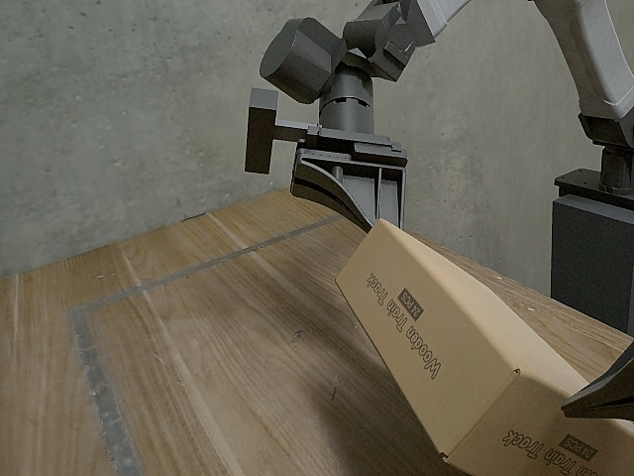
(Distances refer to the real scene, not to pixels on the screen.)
Q: How far is pixel (185, 74) located from pixel (532, 229)?
A: Best guess: 1.023m.
Q: From where this photo was taken, how far away is pixel (341, 273)?
A: 0.470m or so.
Q: Find the distance between pixel (293, 147) and pixel (103, 149).
A: Straight line: 0.361m.
Q: From where the camera stands, is pixel (495, 27) or pixel (532, 229) closer?
A: Looks like pixel (495, 27).
Q: how far pixel (495, 27) from pixel (341, 273)
A: approx 1.021m
Q: From the camera, how far is pixel (73, 328)?
A: Estimated at 0.736m.
Q: how far away is pixel (293, 147) from the camera in this shot
A: Estimated at 1.115m.
